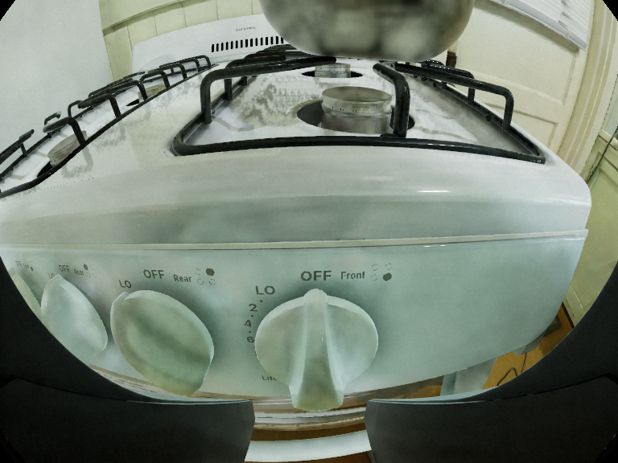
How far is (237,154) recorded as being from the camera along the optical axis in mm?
97

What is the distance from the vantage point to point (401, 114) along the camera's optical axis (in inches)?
3.91

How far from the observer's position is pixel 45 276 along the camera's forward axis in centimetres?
10.1

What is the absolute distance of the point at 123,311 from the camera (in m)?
0.085

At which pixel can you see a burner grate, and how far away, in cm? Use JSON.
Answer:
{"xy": [281, 52], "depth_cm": 20.7}

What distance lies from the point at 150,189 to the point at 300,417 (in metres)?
0.467

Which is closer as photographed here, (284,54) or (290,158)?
(290,158)

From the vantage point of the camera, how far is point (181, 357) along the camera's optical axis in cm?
9.1

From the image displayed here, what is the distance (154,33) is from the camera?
42.7 cm

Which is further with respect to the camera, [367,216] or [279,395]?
[279,395]

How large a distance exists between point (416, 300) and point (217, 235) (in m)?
0.087

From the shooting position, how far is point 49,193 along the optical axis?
0.094 m

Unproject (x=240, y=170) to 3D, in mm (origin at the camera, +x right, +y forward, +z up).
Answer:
(-25, 91, 23)

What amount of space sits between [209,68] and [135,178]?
1.336 ft

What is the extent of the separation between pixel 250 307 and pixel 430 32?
168mm

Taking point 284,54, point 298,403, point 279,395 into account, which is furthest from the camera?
point 284,54

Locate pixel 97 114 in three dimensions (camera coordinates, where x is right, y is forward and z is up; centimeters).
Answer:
(-39.8, 33.4, 22.0)

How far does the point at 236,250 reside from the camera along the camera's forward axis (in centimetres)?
9.5
